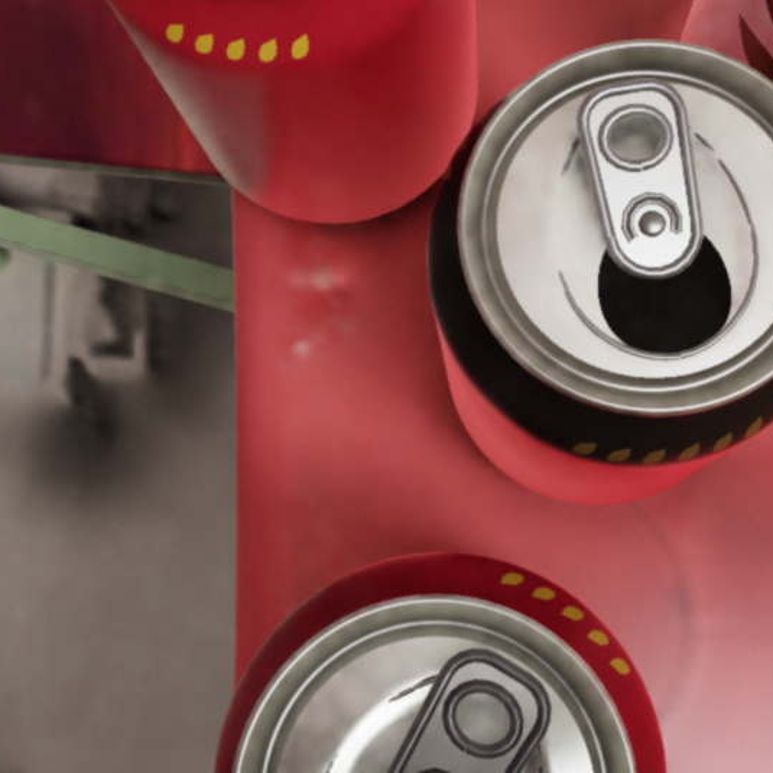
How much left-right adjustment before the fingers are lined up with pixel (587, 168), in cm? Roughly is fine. right 2 cm
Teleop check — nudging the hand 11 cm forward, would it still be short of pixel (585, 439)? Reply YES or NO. NO
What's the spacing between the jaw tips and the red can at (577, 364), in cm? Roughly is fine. 7 cm
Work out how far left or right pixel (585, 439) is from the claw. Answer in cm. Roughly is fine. right 2 cm
